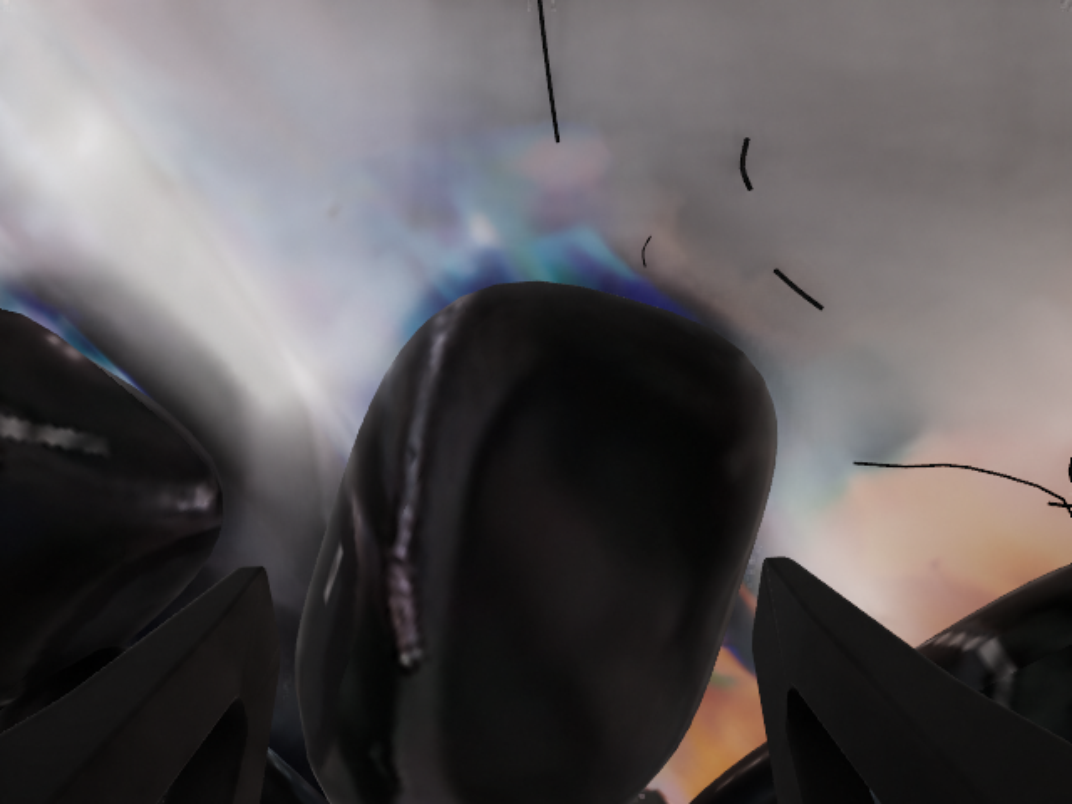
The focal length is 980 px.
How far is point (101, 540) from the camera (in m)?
0.183
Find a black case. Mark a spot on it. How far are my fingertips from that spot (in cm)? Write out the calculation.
Where the fingertips would meet: pixel (516, 602), depth ≈ 11.5 cm
Black case: pixel (590, 593), depth ≈ 17.9 cm
Forward = object depth − fingertip depth = 17.9 − 11.5 = 6.4 cm
Right of the fingertips ≈ 1.2 cm
Down from the fingertips ≈ 1.1 cm
Straight-line distance = √(forward² + right² + down²) = √(6.4² + 1.2² + 1.1²) = 6.6 cm
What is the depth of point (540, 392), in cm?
16.5
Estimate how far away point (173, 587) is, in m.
0.209
